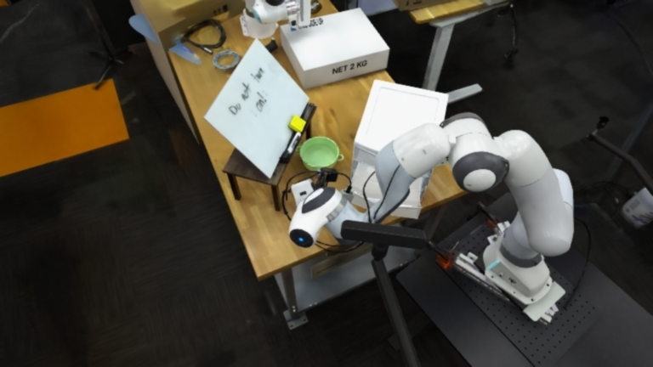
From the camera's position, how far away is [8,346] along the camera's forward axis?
2.004 metres

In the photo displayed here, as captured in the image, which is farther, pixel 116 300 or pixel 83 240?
pixel 83 240

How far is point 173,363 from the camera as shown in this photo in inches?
77.53

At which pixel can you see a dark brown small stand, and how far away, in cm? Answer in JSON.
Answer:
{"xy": [242, 163], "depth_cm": 147.9}

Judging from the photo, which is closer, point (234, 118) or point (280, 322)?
point (234, 118)

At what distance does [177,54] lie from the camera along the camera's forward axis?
2.093m

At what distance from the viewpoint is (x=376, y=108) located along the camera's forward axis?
4.880 ft

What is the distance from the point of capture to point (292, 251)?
1.510 meters

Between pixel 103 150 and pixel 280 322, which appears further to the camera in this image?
pixel 103 150

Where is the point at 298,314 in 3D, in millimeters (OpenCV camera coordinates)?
(-135, 643, 2096)

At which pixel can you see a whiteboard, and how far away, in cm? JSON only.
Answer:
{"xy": [258, 130], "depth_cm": 142.8}

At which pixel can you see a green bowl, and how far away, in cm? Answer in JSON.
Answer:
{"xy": [315, 149], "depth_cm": 176.7}

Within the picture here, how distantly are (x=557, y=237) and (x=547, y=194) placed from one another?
4.52 inches

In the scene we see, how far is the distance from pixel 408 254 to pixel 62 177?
2.062 metres

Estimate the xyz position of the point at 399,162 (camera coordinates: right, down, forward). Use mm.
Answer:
(168, -48, 991)

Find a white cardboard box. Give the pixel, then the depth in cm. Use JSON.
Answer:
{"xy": [335, 50], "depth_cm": 194.9}

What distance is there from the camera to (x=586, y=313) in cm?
138.6

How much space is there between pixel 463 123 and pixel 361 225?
362 millimetres

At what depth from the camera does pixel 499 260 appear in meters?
1.329

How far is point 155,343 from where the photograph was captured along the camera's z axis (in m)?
2.017

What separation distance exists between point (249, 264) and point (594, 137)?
1646 mm
